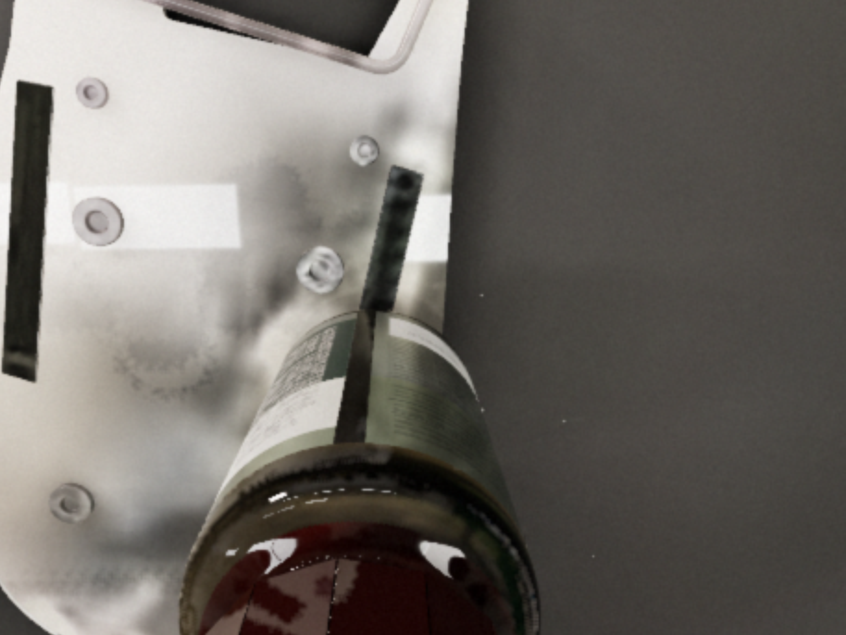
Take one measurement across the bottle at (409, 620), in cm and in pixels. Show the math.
True size: about 5.9 cm
Edge pixels: (179, 599), (540, 633)
Size in pixels = sqrt((540 - 179)^2 + (633 - 599)^2) = 363 px
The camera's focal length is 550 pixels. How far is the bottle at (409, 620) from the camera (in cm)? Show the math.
Distance from the camera = focal length * true size / size in pixels = 550 * 5.9 / 363 = 8.9 cm
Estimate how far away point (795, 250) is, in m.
0.198
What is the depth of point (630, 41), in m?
0.181
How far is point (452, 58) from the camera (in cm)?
16.1
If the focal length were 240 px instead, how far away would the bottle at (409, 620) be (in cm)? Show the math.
Distance from the camera = focal length * true size / size in pixels = 240 * 5.9 / 363 = 3.9 cm
